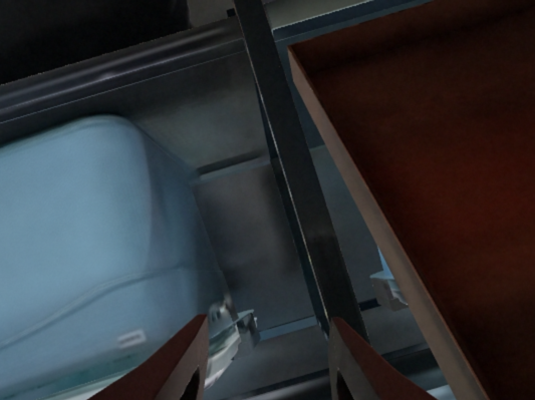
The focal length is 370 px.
Operator: Going 160 millimetres along the direction the fingers point: short of the spot at pixel (469, 216) still?
a. Yes
b. No
Robot: b
Operator: Tell me whether the spot at pixel (47, 179) is left or right of the end effector.
a. left
b. right
Robot: a
Operator: Ignoring left-right and up-down, how far ahead of the fingers along the gripper's axis is the spot at pixel (441, 158)?
a. 158 millimetres
b. 109 millimetres
Robot: b
